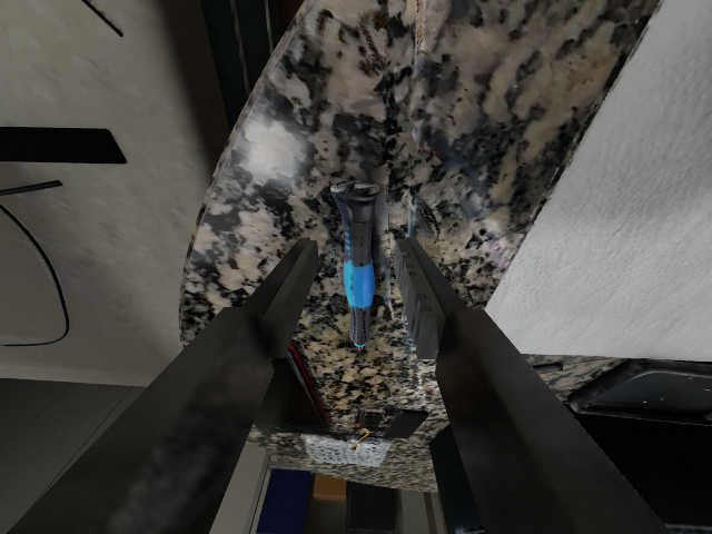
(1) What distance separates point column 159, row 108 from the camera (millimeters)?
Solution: 251 mm
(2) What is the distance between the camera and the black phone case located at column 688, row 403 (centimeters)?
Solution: 18.0 cm
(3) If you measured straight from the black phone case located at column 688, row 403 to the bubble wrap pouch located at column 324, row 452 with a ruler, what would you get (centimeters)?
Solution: 35.0 cm
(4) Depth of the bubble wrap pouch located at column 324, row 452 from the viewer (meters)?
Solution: 0.260 m
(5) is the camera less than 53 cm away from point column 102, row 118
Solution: yes
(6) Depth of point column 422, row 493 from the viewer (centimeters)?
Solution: 129.6 cm
